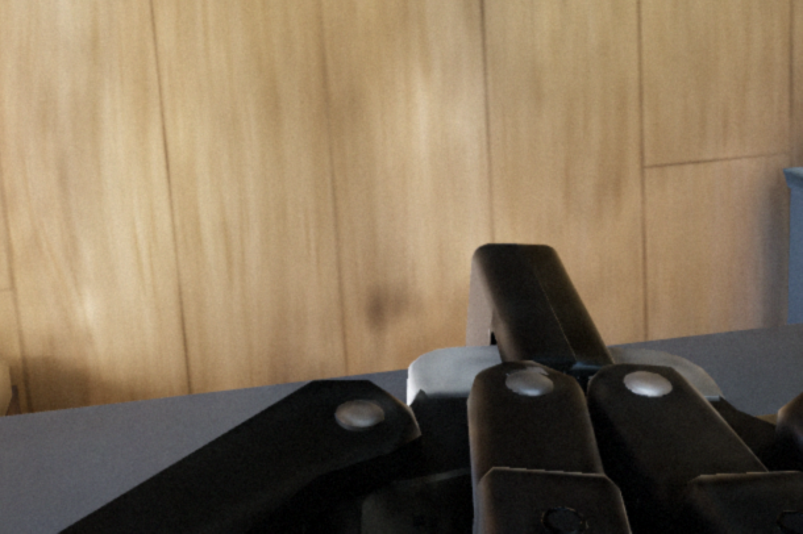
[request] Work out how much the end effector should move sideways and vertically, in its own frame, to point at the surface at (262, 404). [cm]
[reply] left: 3.8, down: 6.2
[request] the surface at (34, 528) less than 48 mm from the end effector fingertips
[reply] No.
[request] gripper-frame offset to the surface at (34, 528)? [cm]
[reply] left: 7.8, down: 5.9, forward: 2.9
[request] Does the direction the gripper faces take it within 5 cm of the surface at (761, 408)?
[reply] No.
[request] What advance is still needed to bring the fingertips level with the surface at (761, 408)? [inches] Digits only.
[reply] 2.3
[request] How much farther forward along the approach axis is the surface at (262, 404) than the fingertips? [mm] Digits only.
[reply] 79
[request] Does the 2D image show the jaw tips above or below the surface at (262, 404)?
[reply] Above.
